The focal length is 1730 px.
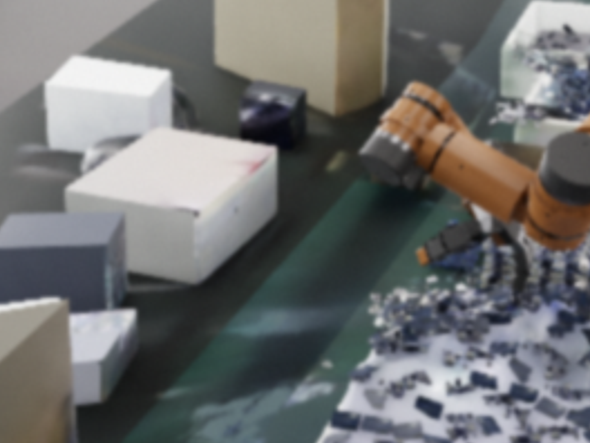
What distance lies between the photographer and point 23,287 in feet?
9.508

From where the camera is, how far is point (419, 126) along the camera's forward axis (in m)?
2.551

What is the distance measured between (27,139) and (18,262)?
91.2 cm

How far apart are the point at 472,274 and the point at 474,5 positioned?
5.551ft

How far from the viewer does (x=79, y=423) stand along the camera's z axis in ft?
8.639

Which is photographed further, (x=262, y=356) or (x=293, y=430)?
(x=262, y=356)

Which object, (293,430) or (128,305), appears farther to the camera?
(128,305)

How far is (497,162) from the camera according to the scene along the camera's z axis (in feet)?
8.256

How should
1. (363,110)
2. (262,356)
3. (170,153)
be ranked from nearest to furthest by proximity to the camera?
(262,356) < (170,153) < (363,110)

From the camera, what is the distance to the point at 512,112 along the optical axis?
3519 mm

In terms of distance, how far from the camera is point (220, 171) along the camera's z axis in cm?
320.7

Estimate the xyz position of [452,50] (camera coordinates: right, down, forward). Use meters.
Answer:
(0.392, -0.425, 4.316)

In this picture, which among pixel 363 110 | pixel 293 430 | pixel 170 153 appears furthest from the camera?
pixel 363 110

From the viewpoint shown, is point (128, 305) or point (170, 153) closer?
point (128, 305)

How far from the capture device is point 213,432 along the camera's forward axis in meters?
2.610

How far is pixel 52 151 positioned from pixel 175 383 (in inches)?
42.31

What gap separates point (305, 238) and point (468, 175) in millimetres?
794

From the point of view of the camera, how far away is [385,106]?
3.942 m

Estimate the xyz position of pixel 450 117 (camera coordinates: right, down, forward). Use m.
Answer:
(0.234, -0.156, 2.611)

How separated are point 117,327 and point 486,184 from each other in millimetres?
657

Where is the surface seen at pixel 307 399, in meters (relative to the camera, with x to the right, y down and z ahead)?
(0.019, 0.279, 2.705)

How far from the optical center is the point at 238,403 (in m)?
2.692

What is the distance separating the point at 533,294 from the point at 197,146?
0.940 metres
